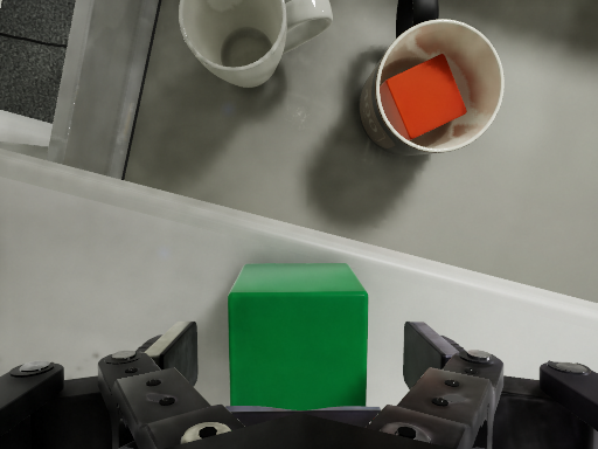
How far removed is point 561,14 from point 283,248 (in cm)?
36.2

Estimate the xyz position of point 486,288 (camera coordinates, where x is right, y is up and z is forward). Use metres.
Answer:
(0.088, -0.030, 0.192)

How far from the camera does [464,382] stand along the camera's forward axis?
76mm

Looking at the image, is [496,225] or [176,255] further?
[496,225]

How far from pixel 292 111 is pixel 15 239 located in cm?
25.0

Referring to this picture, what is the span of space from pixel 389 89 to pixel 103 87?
22.9cm

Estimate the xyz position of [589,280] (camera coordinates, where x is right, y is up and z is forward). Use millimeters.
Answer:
(283, -54, 397)

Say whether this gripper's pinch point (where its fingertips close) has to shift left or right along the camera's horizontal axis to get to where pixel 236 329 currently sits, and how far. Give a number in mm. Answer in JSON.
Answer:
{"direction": "left", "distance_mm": 22}

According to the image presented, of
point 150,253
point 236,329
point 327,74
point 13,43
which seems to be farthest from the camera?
point 13,43

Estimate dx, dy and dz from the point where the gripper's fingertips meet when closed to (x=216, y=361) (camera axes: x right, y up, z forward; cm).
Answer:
(-4.0, -2.1, 4.0)

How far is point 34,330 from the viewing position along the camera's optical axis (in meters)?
0.190

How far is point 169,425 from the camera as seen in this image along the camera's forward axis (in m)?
0.056

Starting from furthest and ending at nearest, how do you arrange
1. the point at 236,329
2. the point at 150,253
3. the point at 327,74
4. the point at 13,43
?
1. the point at 13,43
2. the point at 327,74
3. the point at 150,253
4. the point at 236,329

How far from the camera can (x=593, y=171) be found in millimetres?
384

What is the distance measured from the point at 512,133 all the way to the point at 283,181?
8.57 inches

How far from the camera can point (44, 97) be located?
40.95 inches

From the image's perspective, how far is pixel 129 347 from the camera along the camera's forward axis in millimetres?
192

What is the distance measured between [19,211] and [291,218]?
234mm

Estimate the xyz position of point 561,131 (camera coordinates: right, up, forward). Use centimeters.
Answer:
(24.4, 8.6, 37.9)

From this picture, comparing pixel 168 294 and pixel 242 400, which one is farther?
pixel 168 294

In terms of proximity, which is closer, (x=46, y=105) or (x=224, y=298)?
(x=224, y=298)

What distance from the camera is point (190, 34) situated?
0.933 ft

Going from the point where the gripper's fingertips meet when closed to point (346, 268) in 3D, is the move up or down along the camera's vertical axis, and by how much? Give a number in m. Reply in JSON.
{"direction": "up", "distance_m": 0.026}

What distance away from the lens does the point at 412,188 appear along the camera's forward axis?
0.384 m

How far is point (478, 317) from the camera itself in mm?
193

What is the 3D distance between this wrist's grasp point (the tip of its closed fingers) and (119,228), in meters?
0.098

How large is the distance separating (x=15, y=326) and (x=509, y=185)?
1.291 feet
